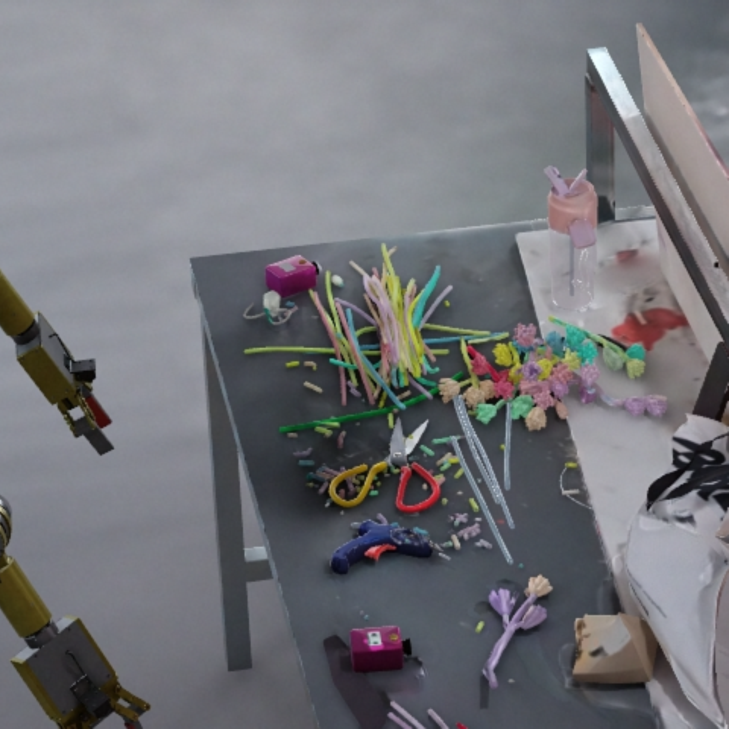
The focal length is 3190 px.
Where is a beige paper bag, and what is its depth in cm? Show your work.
Pixel: (612, 649)
Edges: (613, 683), (618, 612)
Size in pixels = √((618 - 613)² + (683 - 612)²) = 71 px
True size ≈ 8.8 cm
Depth = focal length × true size / size in pixels = 3190 × 8.8 / 71 = 395.4 cm
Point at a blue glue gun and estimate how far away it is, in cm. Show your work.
Pixel: (416, 544)
Edges: (336, 550), (429, 536)
Size in pixels = √((429 - 336)² + (550 - 536)²) = 94 px
True size ≈ 12.8 cm
Depth = focal length × true size / size in pixels = 3190 × 12.8 / 94 = 434.4 cm
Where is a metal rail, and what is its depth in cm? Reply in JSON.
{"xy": [611, 107], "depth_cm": 466.8}
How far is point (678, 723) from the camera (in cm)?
386.7
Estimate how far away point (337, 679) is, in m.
3.983
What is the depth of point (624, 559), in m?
4.016
